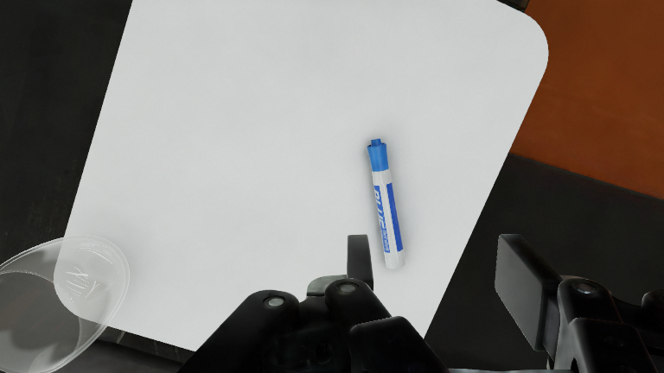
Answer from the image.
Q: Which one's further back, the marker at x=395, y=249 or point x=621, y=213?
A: point x=621, y=213
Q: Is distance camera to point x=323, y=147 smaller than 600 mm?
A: yes
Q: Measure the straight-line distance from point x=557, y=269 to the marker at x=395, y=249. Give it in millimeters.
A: ~870 mm
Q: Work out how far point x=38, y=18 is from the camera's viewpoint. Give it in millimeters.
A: ~977 mm
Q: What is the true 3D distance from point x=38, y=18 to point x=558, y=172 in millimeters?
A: ~1201 mm
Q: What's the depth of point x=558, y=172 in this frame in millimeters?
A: ~1079 mm
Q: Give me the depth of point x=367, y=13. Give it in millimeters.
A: ~399 mm
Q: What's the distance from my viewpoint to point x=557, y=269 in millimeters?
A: ~1126 mm
